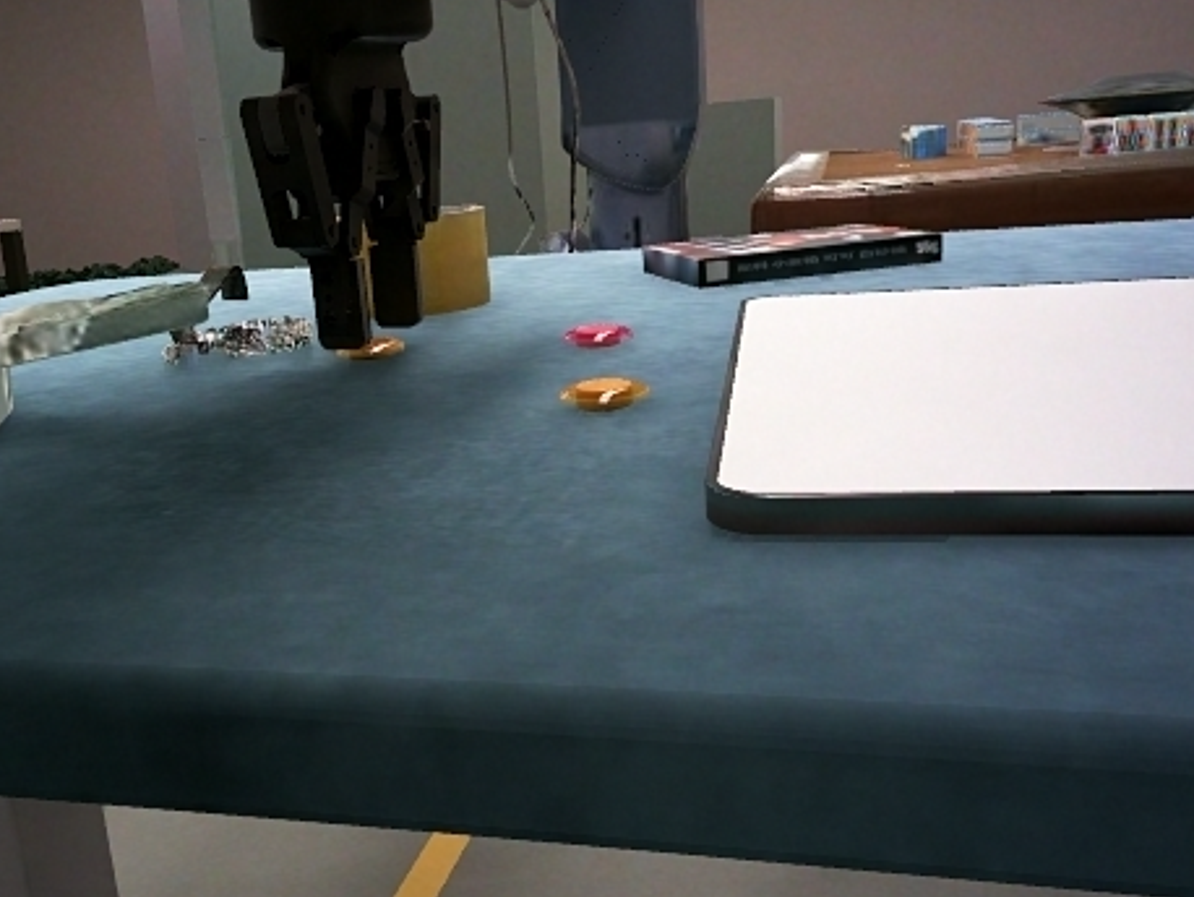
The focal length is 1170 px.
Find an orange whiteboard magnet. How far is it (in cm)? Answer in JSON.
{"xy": [613, 387], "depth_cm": 38.5}
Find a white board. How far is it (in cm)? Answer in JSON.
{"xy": [1049, 444], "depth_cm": 27.5}
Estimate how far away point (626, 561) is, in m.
0.249
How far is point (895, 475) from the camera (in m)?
0.261
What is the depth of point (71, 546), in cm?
29.1
